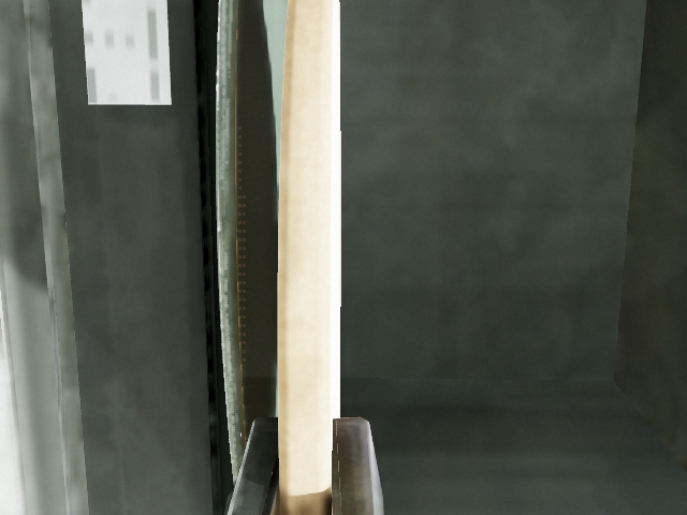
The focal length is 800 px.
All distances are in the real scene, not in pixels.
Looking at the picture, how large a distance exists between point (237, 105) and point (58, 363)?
100 mm

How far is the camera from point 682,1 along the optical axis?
0.520 meters

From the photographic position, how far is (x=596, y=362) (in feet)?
2.133

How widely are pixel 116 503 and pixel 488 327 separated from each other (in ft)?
1.459

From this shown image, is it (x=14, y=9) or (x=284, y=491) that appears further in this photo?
(x=14, y=9)

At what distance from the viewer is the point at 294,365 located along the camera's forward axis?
0.127 metres

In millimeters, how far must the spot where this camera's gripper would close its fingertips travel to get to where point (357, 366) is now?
503

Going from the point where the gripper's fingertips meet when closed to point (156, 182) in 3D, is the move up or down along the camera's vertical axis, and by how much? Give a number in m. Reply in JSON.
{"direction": "up", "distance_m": 0.059}

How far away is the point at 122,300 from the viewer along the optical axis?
226 mm

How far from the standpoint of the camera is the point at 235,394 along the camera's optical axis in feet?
0.626

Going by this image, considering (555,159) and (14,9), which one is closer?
(14,9)

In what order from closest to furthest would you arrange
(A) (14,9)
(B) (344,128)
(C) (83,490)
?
1. (A) (14,9)
2. (C) (83,490)
3. (B) (344,128)

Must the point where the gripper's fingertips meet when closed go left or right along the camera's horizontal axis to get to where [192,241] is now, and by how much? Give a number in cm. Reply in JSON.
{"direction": "left", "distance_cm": 3.5}

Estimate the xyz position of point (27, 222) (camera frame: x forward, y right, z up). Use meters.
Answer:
(0.209, -0.082, 0.009)

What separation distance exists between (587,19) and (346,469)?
20.86 inches

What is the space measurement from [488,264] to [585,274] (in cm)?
7.6

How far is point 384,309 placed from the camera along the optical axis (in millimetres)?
644

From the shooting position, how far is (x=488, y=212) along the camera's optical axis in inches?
24.56

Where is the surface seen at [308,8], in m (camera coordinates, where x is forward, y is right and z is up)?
(0.144, -0.006, 0.045)

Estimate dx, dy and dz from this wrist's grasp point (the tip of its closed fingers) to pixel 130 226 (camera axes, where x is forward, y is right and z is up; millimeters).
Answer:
(66, -52, 47)

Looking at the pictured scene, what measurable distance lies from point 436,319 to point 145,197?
1.474ft

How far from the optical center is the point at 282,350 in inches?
5.00

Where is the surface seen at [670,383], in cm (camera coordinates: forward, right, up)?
(53.4, 21.7, -8.4)

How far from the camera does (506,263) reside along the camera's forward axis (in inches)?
24.91

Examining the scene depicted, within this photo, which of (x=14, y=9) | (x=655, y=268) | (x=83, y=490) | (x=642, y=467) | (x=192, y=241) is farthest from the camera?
(x=655, y=268)
